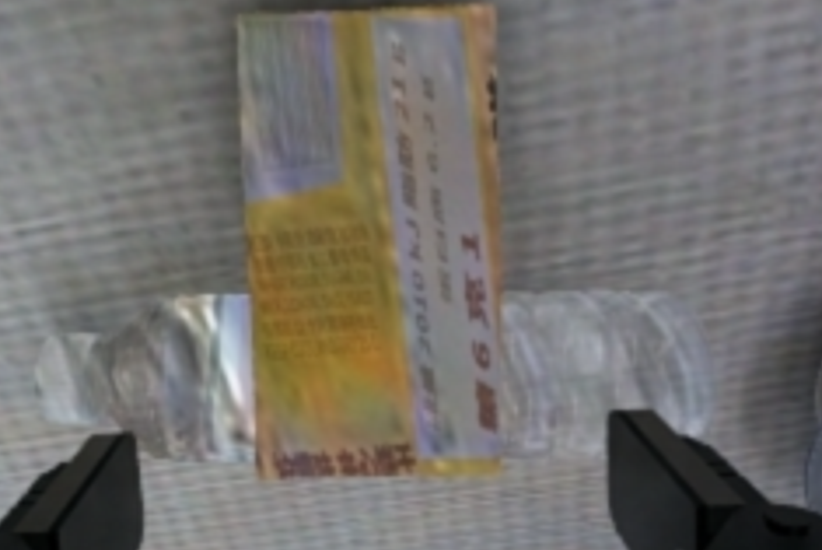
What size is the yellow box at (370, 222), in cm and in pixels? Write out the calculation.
True size ~ 13.0 cm
Endpoints: (366, 10), (376, 475)
Size in the image = sqrt((376 - 366)**2 + (475 - 10)**2) = 465 px
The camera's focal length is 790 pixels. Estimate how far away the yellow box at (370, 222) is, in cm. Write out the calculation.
Distance = focal length * true size / size in the image = 790 * 13.0 / 465 = 22.1 cm
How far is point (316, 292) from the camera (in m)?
0.221
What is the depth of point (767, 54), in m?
0.241
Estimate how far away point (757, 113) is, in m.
0.251
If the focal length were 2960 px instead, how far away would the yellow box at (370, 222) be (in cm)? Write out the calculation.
Distance = focal length * true size / size in the image = 2960 * 13.0 / 465 = 82.8 cm
